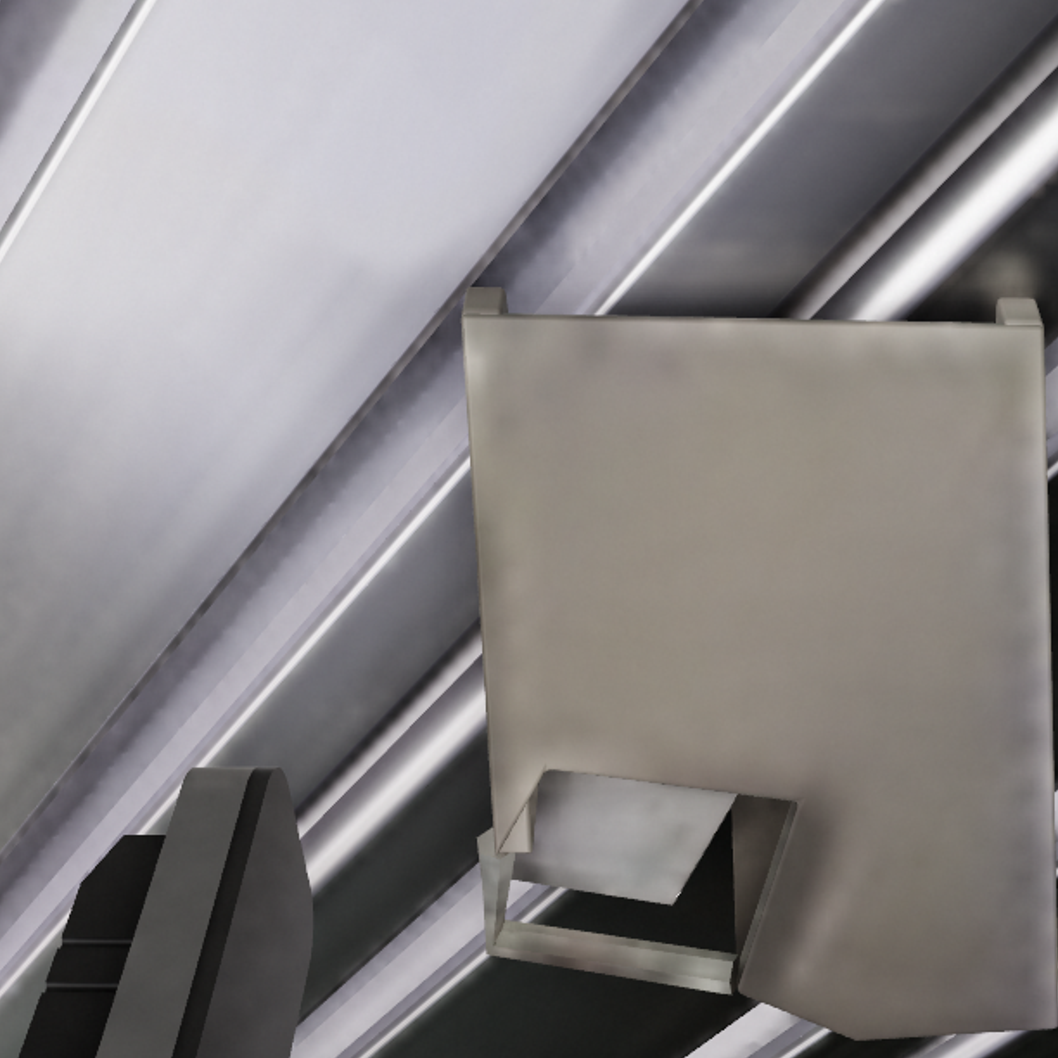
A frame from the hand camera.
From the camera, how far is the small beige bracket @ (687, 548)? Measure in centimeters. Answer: 13.4 centimeters, roughly.
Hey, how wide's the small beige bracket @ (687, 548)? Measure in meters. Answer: Roughly 0.047 meters.
